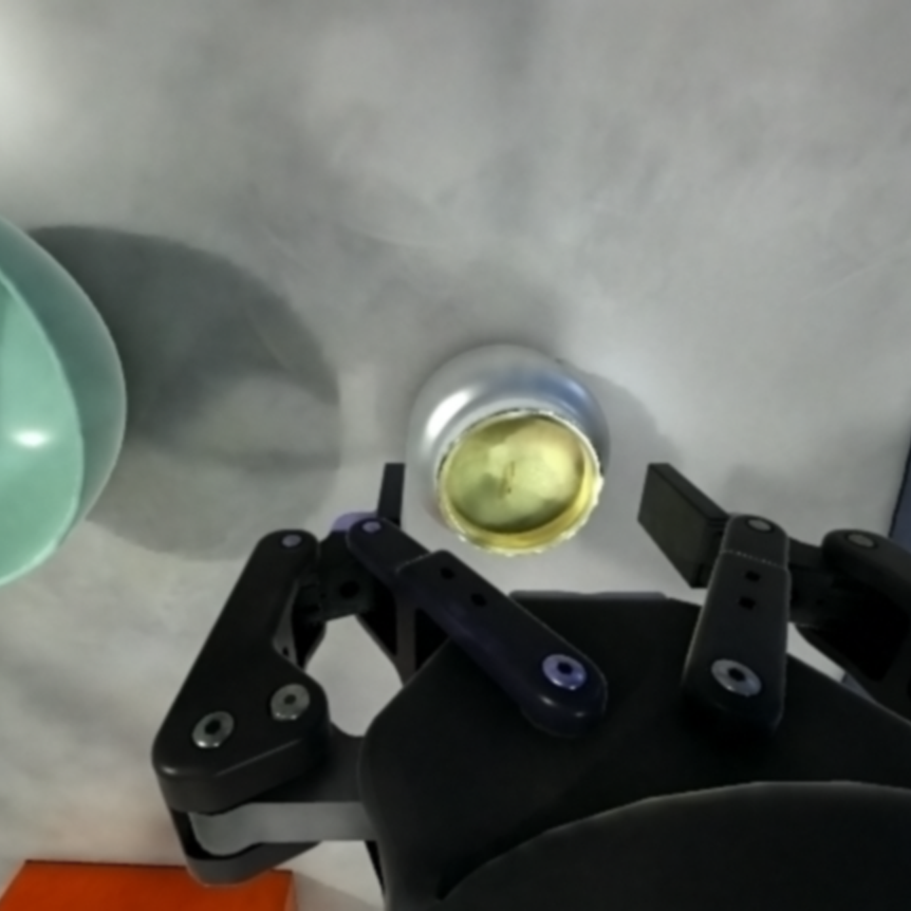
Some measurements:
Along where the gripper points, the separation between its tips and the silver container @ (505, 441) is 12 millimeters.
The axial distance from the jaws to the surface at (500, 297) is 60 millimeters.
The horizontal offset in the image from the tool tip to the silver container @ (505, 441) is 4 millimeters to the left.
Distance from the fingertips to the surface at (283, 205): 142 millimeters.
